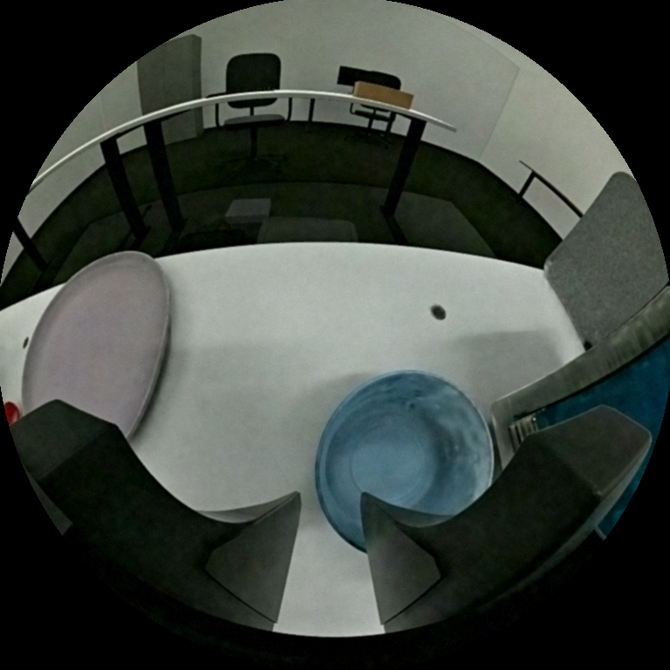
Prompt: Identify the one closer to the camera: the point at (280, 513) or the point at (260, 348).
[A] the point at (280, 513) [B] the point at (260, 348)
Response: A

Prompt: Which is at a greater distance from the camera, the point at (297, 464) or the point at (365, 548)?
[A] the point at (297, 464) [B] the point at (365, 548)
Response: A

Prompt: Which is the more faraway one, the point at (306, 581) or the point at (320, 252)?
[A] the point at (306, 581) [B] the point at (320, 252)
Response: B

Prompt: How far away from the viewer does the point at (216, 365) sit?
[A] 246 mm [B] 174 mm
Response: B

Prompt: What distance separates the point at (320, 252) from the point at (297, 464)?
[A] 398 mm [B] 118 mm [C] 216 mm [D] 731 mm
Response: C

